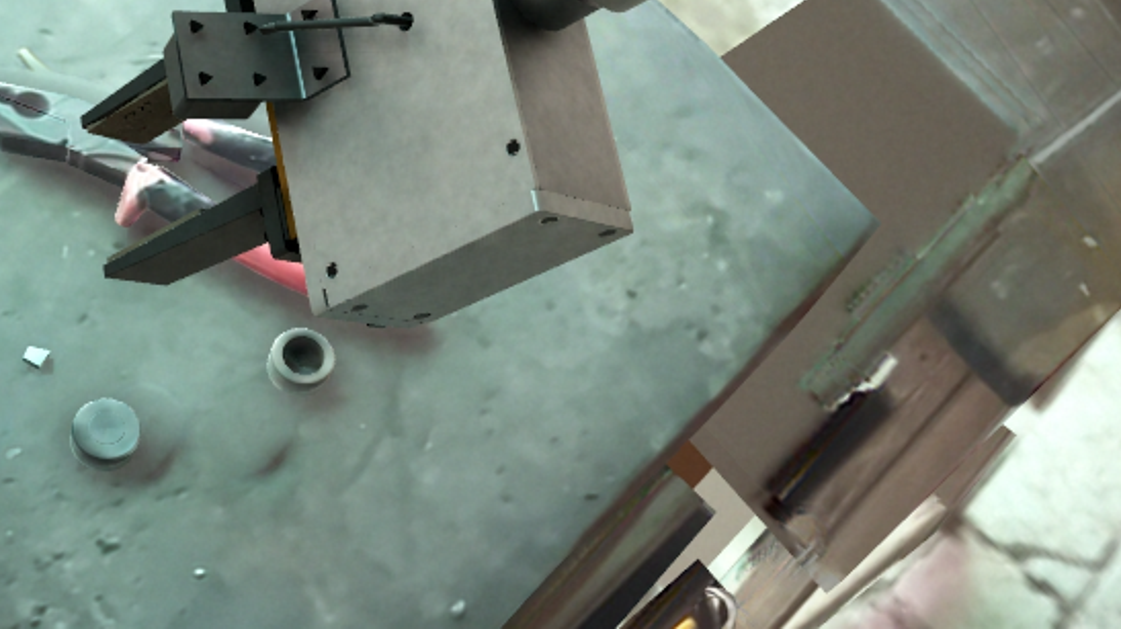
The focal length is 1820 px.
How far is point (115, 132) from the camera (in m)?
0.60
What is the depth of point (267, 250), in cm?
65.8
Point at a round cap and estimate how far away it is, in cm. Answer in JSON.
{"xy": [113, 429], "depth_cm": 61.2}
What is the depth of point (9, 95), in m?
0.67
